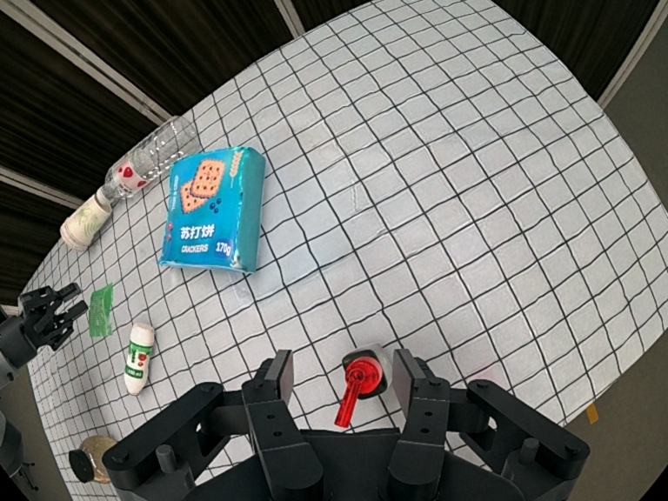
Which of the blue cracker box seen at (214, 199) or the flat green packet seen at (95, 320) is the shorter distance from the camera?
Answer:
The blue cracker box
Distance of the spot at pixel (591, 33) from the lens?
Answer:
18.5 inches
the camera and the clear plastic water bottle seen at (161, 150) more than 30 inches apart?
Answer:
Nope
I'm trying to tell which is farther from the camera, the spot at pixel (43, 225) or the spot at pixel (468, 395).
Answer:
The spot at pixel (43, 225)
